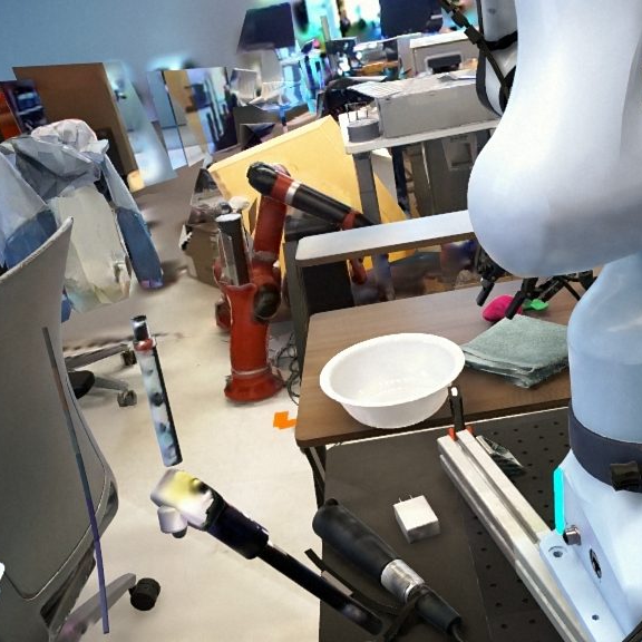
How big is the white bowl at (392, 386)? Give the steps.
Physical span ≈ 19.5 cm
Opposite edges: (320, 380), (453, 380)
Span in the image = 453 - 320 = 133 px
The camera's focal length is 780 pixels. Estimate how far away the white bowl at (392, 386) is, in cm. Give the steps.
Distance from the camera = focal length · physical span / span in the image = 780 · 19.5 / 133 = 114.4 cm
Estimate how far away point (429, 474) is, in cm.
94.6
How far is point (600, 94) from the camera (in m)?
0.49
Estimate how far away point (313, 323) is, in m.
1.49
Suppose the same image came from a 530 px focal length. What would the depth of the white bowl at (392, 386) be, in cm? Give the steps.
Distance from the camera = focal length · physical span / span in the image = 530 · 19.5 / 133 = 77.7 cm
